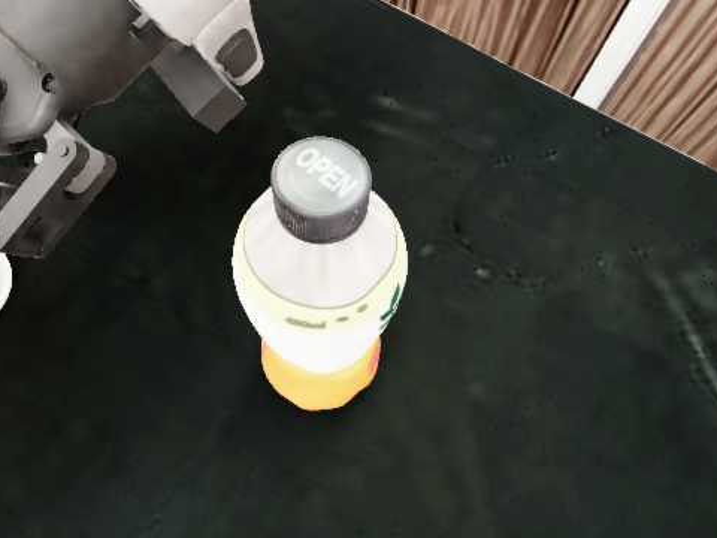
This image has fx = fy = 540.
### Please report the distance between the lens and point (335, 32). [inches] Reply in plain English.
I'd estimate 17.8 inches.

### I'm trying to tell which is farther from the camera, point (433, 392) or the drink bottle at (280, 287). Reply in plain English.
Point (433, 392) is deeper.

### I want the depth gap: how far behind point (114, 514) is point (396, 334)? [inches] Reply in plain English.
2.1 inches.

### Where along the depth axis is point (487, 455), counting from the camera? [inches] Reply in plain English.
Its depth is about 12.3 inches.

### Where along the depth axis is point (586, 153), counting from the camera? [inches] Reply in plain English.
Around 16.4 inches.

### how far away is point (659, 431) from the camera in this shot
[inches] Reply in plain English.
Around 12.8 inches.

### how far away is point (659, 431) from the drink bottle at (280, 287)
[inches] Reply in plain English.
I'd say 10.7 inches.

